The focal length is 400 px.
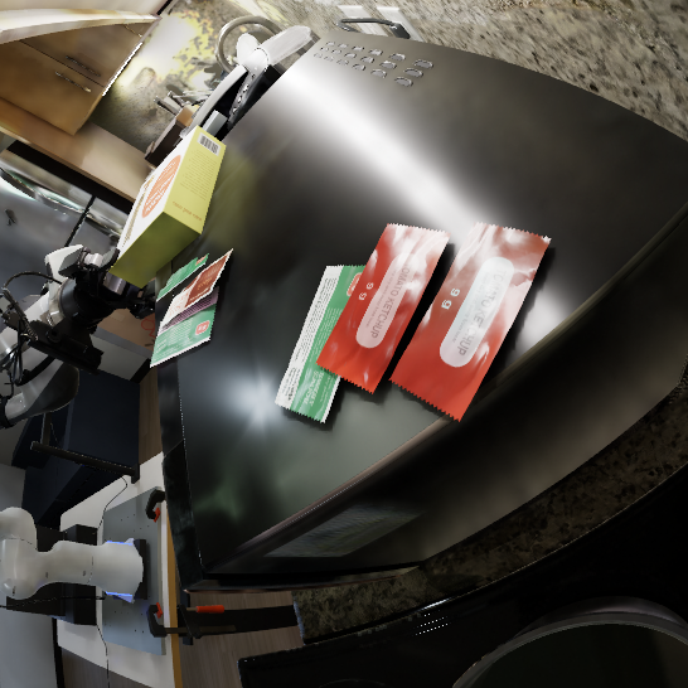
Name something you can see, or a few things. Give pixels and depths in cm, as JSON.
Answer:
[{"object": "brown cabinet", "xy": [45, 92], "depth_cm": 123.9}, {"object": "yellow green box", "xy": [190, 188], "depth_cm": 36.5}]

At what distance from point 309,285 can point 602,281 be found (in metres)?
0.148

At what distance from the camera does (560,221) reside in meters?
0.137

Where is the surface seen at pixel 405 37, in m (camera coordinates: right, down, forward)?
(0.093, -0.405, 0.423)

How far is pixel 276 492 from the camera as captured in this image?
176 millimetres

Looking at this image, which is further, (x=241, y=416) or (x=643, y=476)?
(x=643, y=476)

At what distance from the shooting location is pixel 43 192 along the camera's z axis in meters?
1.294

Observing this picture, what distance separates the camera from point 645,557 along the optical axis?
0.726 ft

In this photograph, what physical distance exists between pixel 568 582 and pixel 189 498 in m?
0.299

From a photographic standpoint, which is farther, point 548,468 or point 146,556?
point 146,556

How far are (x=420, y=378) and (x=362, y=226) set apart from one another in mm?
99

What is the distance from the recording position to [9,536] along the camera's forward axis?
0.614m

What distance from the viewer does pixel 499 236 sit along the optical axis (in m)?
0.149

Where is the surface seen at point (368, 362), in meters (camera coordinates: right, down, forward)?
(0.010, 0.007, 0.165)

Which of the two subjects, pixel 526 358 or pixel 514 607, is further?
pixel 514 607

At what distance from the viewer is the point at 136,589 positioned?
31.88 inches

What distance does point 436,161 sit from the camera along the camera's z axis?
192 millimetres

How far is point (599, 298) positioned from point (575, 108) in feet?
0.330
